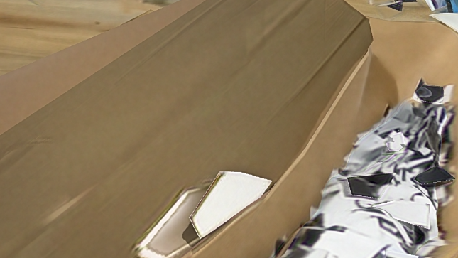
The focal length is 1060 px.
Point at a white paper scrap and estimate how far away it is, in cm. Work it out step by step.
Position in the image: (223, 190)
Edges: (214, 179), (238, 212)
Span in pixels = sqrt((238 - 214)^2 + (212 - 179)^2) = 41 px
Physical span ≈ 3.0 cm
Distance from the camera = focal length * physical span / span in pixels = 1060 * 3.0 / 41 = 77.6 cm
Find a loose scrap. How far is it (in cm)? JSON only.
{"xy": [441, 174], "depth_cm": 91.3}
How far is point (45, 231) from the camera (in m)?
0.763
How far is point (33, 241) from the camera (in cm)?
75.8
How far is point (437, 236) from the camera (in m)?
0.869
